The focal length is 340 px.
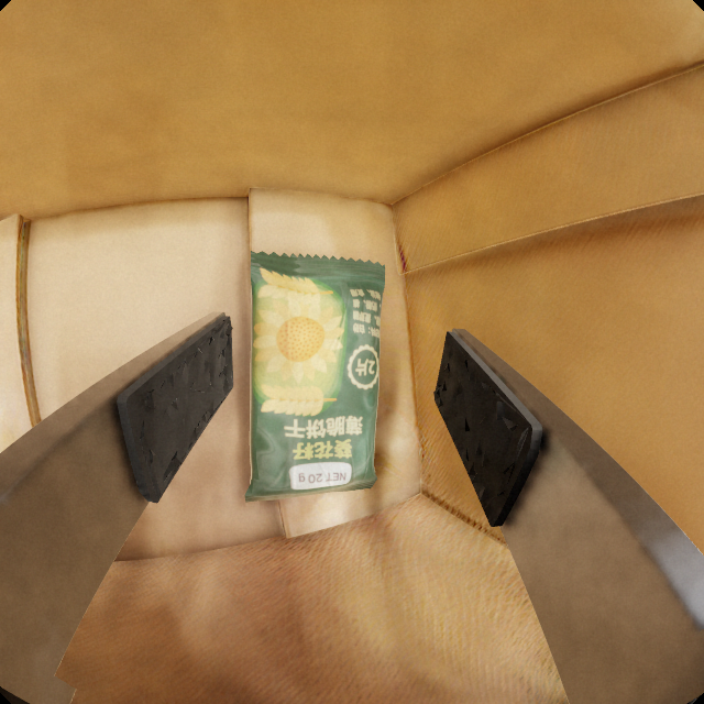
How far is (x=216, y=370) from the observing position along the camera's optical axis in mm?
81

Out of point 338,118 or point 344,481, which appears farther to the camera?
point 344,481

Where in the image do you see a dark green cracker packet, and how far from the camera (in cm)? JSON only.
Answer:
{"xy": [308, 338], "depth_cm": 11.1}

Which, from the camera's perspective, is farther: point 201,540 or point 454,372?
point 201,540

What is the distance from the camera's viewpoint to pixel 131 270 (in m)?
0.100

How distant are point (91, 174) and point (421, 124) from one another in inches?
3.82

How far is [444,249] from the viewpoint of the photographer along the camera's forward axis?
116 mm

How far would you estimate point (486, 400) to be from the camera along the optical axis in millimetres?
61

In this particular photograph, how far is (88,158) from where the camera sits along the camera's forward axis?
62 millimetres

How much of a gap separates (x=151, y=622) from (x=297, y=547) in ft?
0.214

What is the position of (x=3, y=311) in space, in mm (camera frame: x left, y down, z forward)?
(121, -14, 72)

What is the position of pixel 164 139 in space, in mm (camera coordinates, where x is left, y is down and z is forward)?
(49, -55, 66)

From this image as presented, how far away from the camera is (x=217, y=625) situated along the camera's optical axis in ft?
0.246

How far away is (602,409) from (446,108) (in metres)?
0.088

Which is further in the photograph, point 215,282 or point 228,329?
point 215,282

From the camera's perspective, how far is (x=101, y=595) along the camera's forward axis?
7.5 centimetres

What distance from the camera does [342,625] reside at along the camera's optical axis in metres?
0.078

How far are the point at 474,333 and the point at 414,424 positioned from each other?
0.055 m
